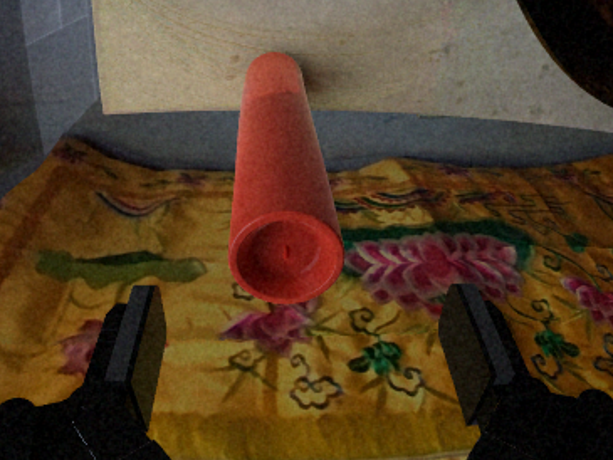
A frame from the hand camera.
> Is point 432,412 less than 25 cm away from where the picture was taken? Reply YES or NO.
NO
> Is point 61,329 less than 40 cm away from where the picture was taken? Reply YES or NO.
NO
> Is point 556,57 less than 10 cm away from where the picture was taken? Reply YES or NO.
NO
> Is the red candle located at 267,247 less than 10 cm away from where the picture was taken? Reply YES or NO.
NO
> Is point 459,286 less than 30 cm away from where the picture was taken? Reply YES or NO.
YES
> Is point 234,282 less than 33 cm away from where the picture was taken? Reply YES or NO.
NO
